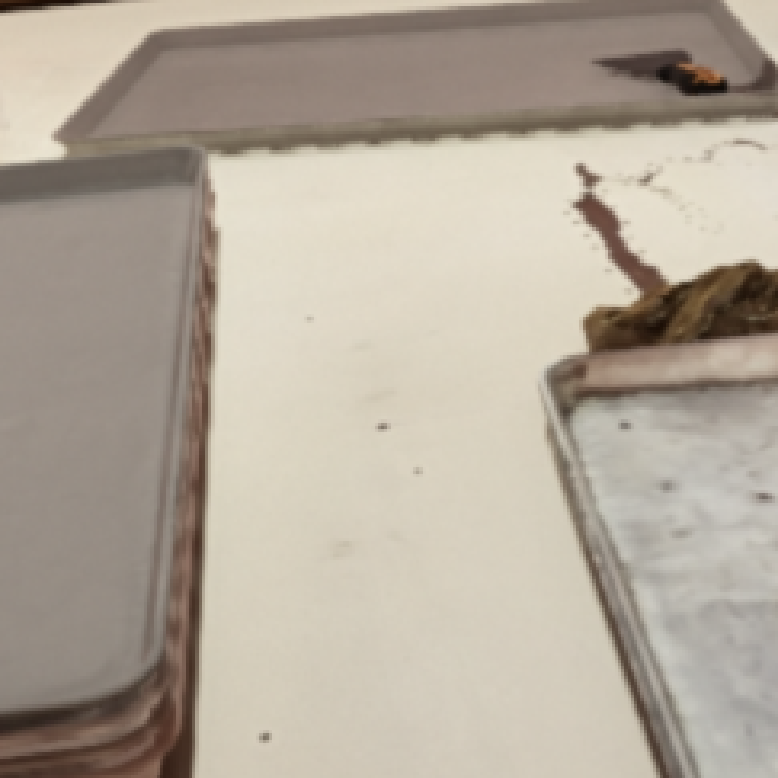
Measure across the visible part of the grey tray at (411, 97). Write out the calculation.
Real span ≈ 68.3 cm
Edge pixels: (90, 95), (765, 50)
Apparent span = √((765 - 90)² + (95 - 50)²) = 676 px
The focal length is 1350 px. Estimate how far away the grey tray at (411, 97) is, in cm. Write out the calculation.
Depth = focal length · real span / apparent span = 1350 · 68.3 / 676 = 136.4 cm
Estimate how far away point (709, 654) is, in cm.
53.3
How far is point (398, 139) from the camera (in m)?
1.202
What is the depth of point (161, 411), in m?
0.690
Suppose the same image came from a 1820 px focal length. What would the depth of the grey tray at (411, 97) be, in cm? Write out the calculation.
Depth = focal length · real span / apparent span = 1820 · 68.3 / 676 = 183.9 cm
